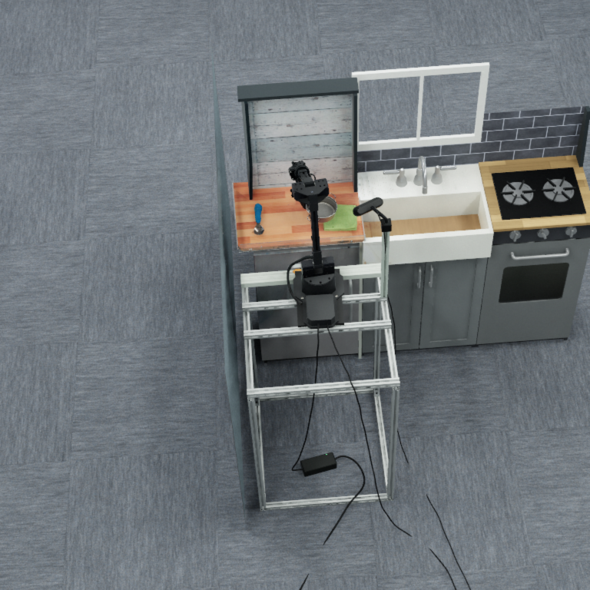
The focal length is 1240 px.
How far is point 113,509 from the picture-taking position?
13.524 feet

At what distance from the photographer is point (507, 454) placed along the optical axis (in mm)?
4202

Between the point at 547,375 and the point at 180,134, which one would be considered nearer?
the point at 547,375

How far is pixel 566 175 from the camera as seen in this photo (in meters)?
4.056

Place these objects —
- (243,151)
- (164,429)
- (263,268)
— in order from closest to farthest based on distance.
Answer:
1. (263,268)
2. (164,429)
3. (243,151)

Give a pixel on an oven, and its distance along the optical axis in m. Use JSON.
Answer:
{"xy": [517, 308], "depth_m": 4.297}

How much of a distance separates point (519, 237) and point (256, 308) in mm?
898

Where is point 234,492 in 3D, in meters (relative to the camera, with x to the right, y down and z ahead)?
(-0.201, 0.659, 4.146)

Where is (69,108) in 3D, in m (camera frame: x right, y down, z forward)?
(-0.967, -0.799, 5.333)

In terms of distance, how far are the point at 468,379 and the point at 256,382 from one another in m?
0.752

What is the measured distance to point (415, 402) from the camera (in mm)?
4343

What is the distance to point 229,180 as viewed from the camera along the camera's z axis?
16.522 feet

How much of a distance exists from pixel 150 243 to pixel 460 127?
139.2 cm

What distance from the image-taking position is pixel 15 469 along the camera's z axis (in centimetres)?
423.2

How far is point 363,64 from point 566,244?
68.19 inches

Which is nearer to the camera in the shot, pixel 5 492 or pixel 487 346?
pixel 5 492

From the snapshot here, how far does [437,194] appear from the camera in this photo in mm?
4039

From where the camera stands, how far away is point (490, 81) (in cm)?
534.7
